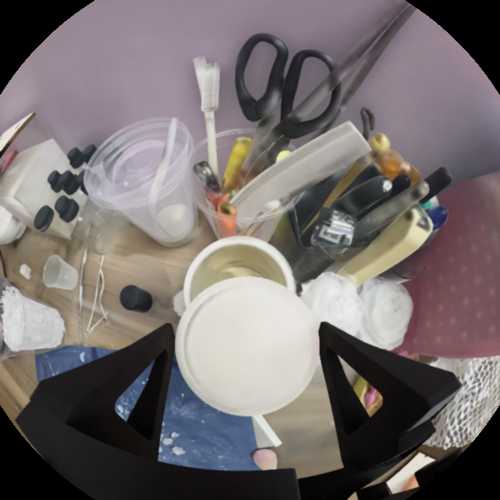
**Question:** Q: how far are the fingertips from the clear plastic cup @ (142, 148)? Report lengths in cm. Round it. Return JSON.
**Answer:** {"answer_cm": 16}

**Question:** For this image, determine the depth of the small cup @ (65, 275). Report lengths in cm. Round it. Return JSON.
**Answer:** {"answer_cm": 17}

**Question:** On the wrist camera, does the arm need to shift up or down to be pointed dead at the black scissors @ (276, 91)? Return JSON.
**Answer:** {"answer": "up"}

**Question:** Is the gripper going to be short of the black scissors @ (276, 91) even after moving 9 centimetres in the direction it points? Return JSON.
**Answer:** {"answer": false}

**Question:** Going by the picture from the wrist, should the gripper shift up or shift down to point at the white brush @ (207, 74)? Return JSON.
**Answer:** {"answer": "up"}

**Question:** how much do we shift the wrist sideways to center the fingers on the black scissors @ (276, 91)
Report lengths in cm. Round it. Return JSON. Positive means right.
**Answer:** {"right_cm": 2}

